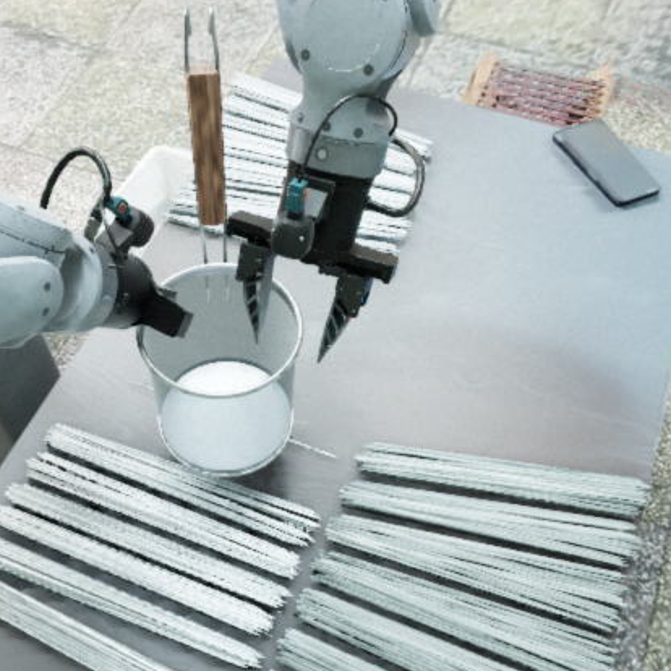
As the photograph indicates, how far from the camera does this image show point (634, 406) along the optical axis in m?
0.98

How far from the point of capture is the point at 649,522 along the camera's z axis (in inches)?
55.72

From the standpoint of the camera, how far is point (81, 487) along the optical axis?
85.3cm

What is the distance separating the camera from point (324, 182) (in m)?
0.60

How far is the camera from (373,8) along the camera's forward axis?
54.0 cm

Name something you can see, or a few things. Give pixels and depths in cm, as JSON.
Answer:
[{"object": "black flat slab", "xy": [581, 143], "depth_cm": 123.6}]

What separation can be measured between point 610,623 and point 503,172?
0.67 meters

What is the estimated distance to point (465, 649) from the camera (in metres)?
0.79

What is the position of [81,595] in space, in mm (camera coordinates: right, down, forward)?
(-267, 275, 778)

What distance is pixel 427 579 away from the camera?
0.83m

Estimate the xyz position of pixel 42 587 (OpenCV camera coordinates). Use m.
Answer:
(-0.315, 0.272, 0.793)

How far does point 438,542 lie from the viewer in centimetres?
83.9
